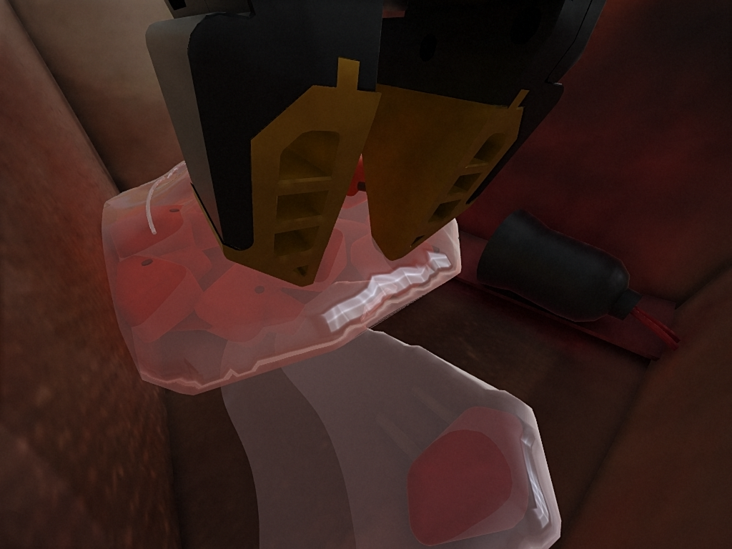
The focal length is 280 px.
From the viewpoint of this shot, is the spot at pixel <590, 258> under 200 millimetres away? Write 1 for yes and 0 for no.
1
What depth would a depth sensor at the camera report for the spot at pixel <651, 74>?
It's roughly 110 millimetres from the lens.
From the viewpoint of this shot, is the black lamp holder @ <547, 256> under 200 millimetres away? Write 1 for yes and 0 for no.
1
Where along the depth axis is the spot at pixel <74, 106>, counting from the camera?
Roughly 142 millimetres.
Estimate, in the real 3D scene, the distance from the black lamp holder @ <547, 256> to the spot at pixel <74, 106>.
It's about 240 millimetres.
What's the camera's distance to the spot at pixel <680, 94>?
Its depth is about 107 millimetres.
